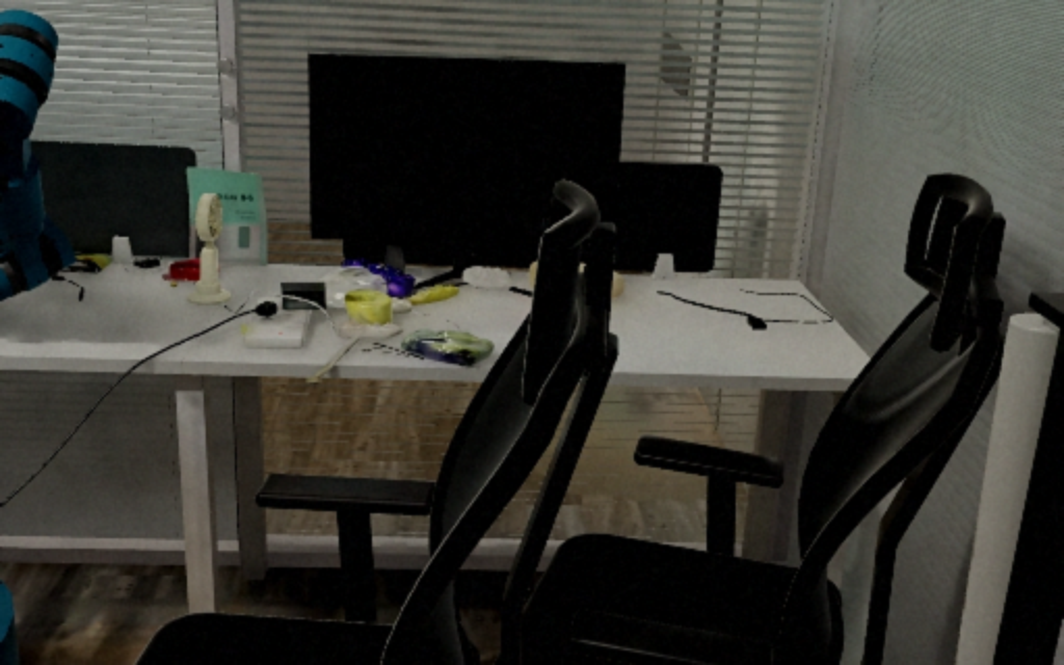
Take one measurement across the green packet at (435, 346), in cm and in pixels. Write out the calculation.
Physical size ≈ 16.6 cm
Edge pixels: (401, 344), (494, 350)
Size in the image = √((494 - 401)² + (350 - 344)²) = 93 px
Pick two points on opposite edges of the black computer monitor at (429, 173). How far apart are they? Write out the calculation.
Physical size ≈ 62.1 cm
Edge pixels: (310, 170), (619, 178)
Size in the image = √((619 - 310)² + (178 - 170)²) = 309 px
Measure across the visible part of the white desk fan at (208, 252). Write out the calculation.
Physical size ≈ 21.6 cm
Edge pixels: (208, 193), (208, 305)
Size in the image = 305 - 193 = 112 px
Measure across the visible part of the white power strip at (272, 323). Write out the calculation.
Physical size ≈ 10.1 cm
Edge pixels: (249, 323), (307, 323)
Size in the image = 307 - 249 = 58 px
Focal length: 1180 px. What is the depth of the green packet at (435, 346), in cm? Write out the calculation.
Distance from the camera = focal length × physical size / size in the image = 1180 × 16.6 / 93 = 210.6 cm
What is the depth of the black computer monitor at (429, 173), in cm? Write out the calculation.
Distance from the camera = focal length × physical size / size in the image = 1180 × 62.1 / 309 = 237.1 cm
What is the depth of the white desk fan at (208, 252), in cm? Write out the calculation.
Distance from the camera = focal length × physical size / size in the image = 1180 × 21.6 / 112 = 227.6 cm
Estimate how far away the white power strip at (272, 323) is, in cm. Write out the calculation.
Distance from the camera = focal length × physical size / size in the image = 1180 × 10.1 / 58 = 205.5 cm
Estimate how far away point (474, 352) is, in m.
2.018
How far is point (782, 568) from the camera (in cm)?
201.9
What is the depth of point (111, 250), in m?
2.510
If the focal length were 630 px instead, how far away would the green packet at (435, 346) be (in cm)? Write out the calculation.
Distance from the camera = focal length × physical size / size in the image = 630 × 16.6 / 93 = 112.5 cm
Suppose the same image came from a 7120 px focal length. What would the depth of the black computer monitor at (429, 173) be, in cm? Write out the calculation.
Distance from the camera = focal length × physical size / size in the image = 7120 × 62.1 / 309 = 1430.9 cm
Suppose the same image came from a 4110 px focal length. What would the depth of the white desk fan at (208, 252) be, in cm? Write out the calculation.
Distance from the camera = focal length × physical size / size in the image = 4110 × 21.6 / 112 = 792.6 cm
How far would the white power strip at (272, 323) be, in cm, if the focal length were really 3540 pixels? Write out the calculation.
Distance from the camera = focal length × physical size / size in the image = 3540 × 10.1 / 58 = 616.4 cm
